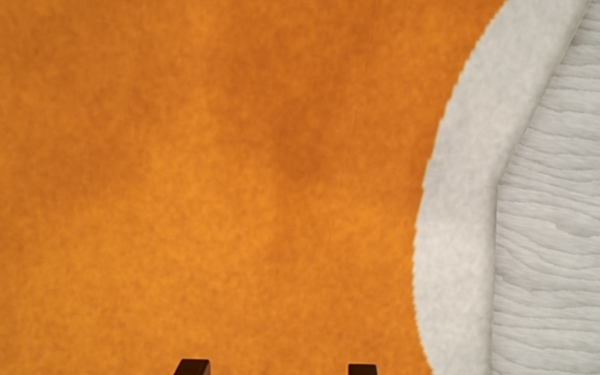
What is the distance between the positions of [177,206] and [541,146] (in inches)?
4.68

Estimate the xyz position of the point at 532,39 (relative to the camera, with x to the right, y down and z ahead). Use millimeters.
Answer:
(72, -46, 199)

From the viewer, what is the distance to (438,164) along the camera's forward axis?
20.6 centimetres

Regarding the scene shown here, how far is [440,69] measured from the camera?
20.0cm

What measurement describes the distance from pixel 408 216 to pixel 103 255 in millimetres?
98

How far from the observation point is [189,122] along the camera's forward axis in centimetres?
19.9

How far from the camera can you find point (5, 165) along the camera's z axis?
19.9 cm

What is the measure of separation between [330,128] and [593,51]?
0.087 m

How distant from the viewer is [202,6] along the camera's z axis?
19.3cm

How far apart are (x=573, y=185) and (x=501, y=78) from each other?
45 millimetres

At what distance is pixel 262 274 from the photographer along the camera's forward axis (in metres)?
0.210

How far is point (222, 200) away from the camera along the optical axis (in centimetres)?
20.5

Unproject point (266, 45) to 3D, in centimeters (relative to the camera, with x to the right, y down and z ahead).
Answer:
(-1.0, -4.3, 19.6)

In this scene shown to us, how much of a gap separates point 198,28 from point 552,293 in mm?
146

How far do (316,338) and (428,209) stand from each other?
2.22 inches

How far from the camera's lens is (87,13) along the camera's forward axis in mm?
191

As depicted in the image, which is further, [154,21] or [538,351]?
[538,351]

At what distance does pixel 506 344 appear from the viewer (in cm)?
22.4

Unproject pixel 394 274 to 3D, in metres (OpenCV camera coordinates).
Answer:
(0.031, 0.028, 0.212)

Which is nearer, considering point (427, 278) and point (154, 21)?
point (154, 21)
